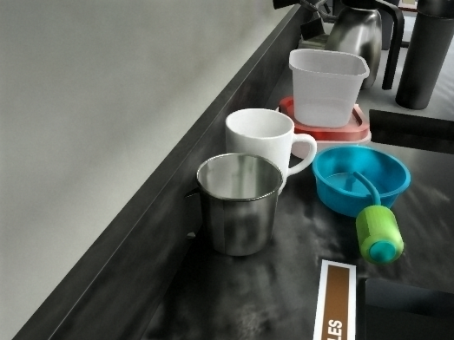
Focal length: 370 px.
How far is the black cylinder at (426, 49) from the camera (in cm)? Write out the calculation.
Real size ≈ 6.8 cm
Edges: (408, 44), (445, 56)
Size in the image = sqrt((445 - 408)^2 + (56 - 44)^2) = 39 px
Depth = focal length * real size / size in the image = 370 * 6.8 / 39 = 64.5 cm
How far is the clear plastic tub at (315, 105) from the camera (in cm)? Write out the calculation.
Real size ≈ 8.6 cm
Edges: (293, 85), (358, 92)
Size in the image = sqrt((358 - 293)^2 + (92 - 85)^2) = 65 px
Depth = focal length * real size / size in the image = 370 * 8.6 / 65 = 49.0 cm
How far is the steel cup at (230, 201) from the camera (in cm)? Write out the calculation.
Real size ≈ 10.7 cm
Edges: (220, 253), (240, 152)
Size in the image = sqrt((240 - 220)^2 + (253 - 152)^2) = 103 px
Depth = focal length * real size / size in the image = 370 * 10.7 / 103 = 38.4 cm
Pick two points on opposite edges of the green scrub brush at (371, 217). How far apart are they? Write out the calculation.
Real size ≈ 3.6 cm
Edges: (356, 220), (393, 214)
Size in the image = sqrt((393 - 356)^2 + (220 - 214)^2) = 37 px
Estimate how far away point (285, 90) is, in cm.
76.0
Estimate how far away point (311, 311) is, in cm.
33.3
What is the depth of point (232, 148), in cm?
41.6
